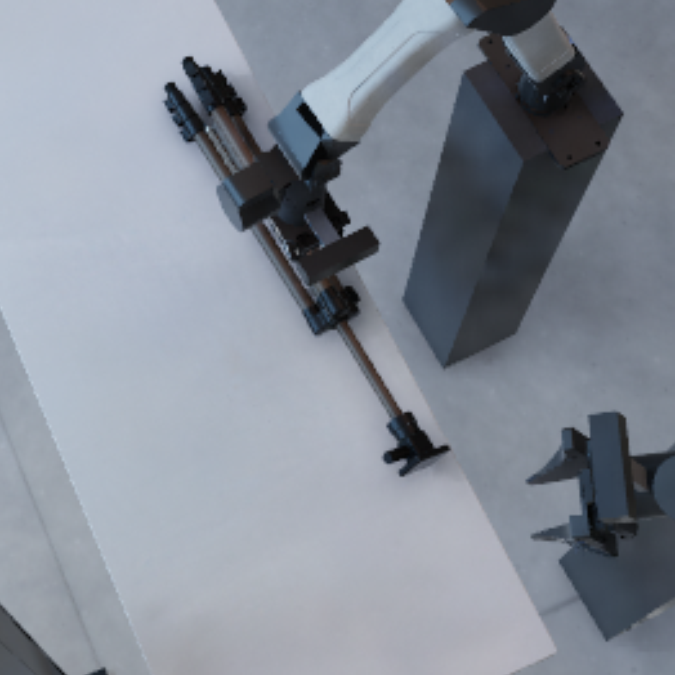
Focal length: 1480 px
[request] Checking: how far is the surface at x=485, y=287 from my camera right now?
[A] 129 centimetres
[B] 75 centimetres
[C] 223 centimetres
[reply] [C]
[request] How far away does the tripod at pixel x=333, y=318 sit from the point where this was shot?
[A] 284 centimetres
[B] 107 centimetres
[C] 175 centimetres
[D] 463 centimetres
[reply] [C]
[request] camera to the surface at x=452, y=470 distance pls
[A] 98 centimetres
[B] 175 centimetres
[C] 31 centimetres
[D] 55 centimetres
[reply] [B]
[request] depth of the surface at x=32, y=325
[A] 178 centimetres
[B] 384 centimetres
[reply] [A]
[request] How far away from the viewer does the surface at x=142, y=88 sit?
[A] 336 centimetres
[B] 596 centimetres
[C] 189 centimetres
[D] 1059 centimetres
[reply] [C]
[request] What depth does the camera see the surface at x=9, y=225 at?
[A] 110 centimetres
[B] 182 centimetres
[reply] [B]
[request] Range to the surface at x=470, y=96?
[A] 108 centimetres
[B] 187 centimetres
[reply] [B]
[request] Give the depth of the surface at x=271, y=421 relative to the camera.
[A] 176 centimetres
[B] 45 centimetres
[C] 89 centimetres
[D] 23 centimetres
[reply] [A]
